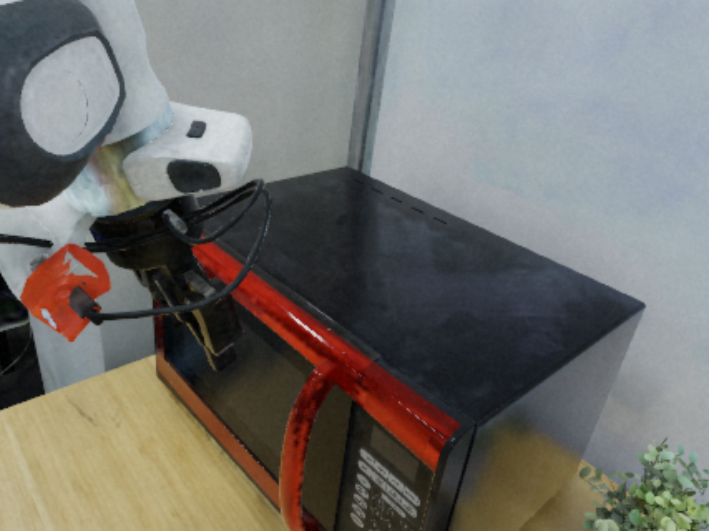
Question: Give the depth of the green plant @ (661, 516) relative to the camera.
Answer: It's 52.6 cm away.

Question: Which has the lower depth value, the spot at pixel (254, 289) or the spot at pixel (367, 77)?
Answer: The spot at pixel (254, 289) sits closer.

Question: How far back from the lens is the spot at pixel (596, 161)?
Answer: Somewhere near 75.6 cm.

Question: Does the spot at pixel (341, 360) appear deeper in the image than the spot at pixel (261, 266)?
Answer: no

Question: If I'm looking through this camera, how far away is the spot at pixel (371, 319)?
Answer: Looks like 55.8 cm.

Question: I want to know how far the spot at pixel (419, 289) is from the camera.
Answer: Its depth is about 61.9 cm.

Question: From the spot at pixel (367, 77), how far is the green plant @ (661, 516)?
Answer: Straight line: 75.8 cm.

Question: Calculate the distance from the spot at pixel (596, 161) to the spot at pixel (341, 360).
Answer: I'd say 45.6 cm.

